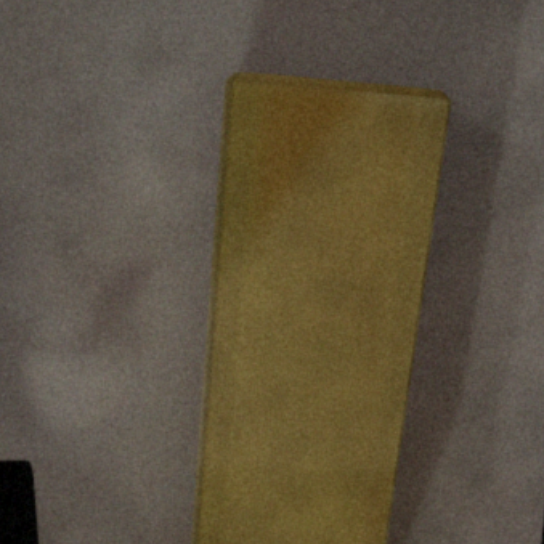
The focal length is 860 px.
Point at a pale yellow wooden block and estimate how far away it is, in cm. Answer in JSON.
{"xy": [302, 150], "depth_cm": 9.9}
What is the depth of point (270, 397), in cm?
10.8
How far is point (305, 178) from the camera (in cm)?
10.0
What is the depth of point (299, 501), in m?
0.112
